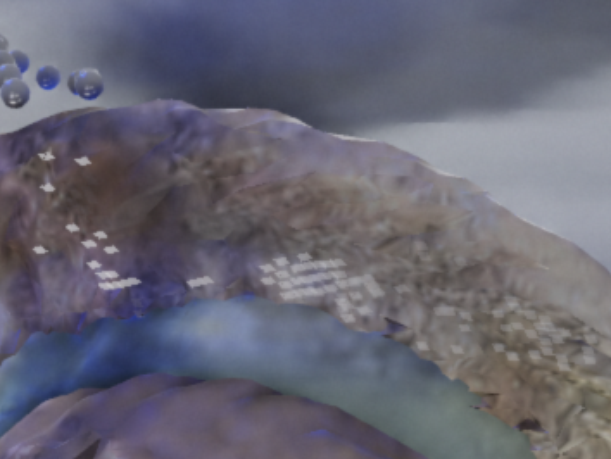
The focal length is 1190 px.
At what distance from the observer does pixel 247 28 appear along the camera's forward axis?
0.399 feet

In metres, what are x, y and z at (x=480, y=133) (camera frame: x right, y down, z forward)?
(0.021, -0.011, 0.141)

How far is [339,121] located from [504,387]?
64 millimetres

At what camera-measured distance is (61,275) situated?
0.084 meters

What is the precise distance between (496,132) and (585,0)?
0.026m

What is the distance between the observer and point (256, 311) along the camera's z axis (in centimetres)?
7.9

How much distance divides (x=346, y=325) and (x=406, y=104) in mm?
60

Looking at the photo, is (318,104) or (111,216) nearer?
(111,216)

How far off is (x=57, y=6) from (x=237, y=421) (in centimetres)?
5.9

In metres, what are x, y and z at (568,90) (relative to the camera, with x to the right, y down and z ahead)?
(0.029, -0.015, 0.132)

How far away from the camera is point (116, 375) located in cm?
8.0

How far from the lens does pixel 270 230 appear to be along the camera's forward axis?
0.079m

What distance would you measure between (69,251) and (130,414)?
14 mm

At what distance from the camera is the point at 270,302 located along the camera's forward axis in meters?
0.079

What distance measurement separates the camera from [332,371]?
7.8 centimetres

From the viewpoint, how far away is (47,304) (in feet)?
0.278

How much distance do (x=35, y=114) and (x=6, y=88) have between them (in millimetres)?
59

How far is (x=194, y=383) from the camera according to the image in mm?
79

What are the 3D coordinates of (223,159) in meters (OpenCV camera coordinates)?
(-0.005, -0.005, 0.077)
